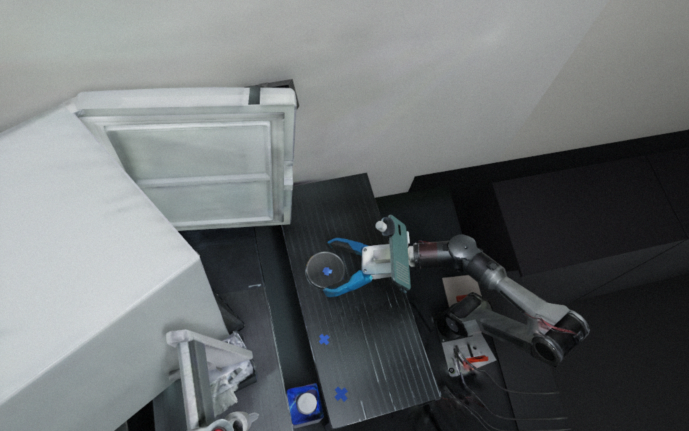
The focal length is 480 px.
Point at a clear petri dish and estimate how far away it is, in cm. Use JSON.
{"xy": [317, 267], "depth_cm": 114.1}
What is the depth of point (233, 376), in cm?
90.9
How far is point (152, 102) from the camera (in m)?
0.749
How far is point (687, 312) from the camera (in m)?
2.197
